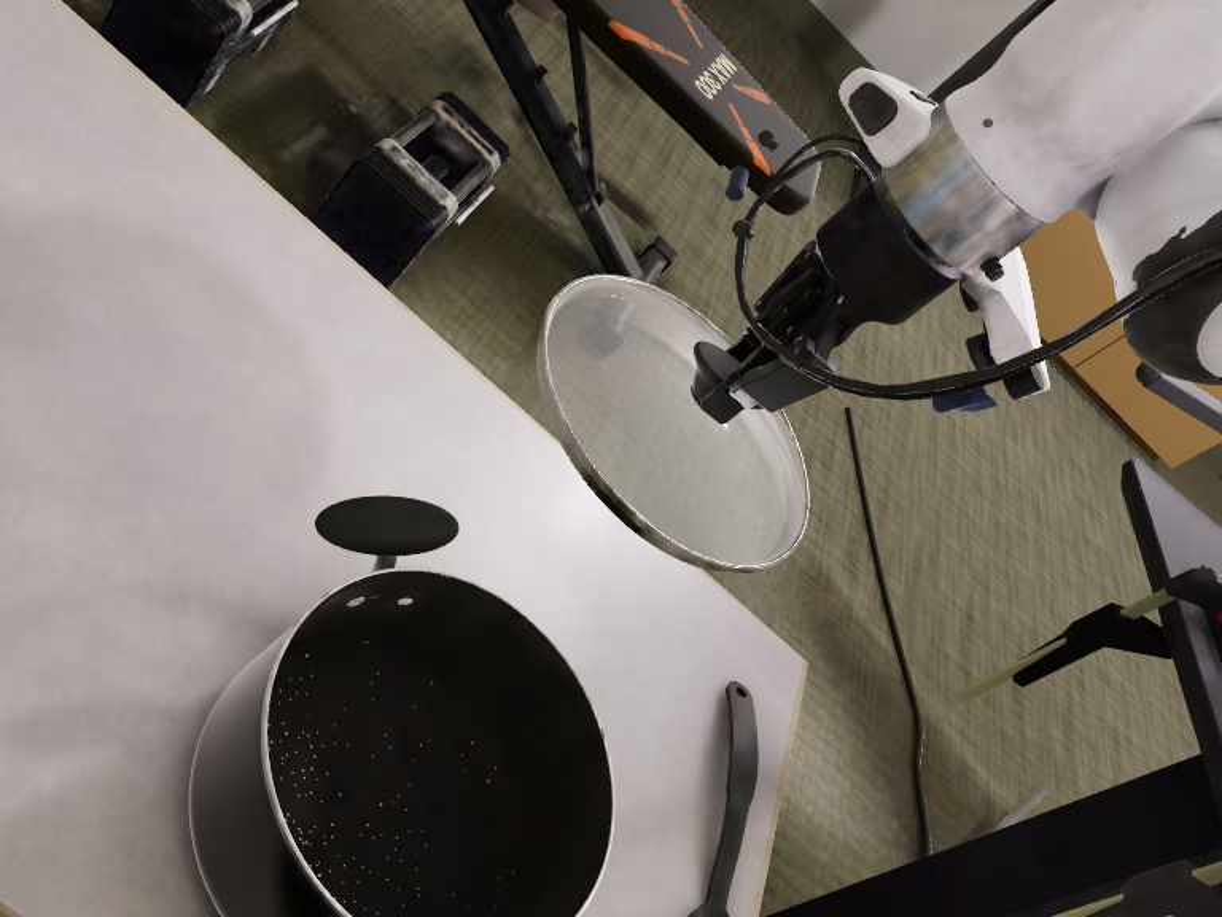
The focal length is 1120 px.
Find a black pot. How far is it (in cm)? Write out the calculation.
Position in the image: (390, 811)
Endpoints: (215, 706), (593, 706)
Size in the image = 593 − 215 = 378 px
True size ≈ 22.6 cm
Distance from the camera = focal length × true size / size in the image = 1120 × 22.6 / 378 = 67.0 cm
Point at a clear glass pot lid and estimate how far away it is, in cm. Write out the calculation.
Position in the image: (632, 392)
Endpoints: (566, 286), (772, 566)
Size in the image = √((772 − 566)² + (566 − 286)²) = 348 px
True size ≈ 22.8 cm
Distance from the camera = focal length × true size / size in the image = 1120 × 22.8 / 348 = 73.4 cm
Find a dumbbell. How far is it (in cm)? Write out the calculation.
Position in the image: (384, 195)
Endpoints: (372, 147), (449, 224)
Size in the image = √((449 − 372)² + (224 − 147)²) = 109 px
True size ≈ 14.5 cm
Distance from the camera = focal length × true size / size in the image = 1120 × 14.5 / 109 = 149.0 cm
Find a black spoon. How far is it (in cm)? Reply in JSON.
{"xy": [743, 758], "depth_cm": 89.7}
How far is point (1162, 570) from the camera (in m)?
0.938
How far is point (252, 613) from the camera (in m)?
0.710
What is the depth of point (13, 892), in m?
0.546
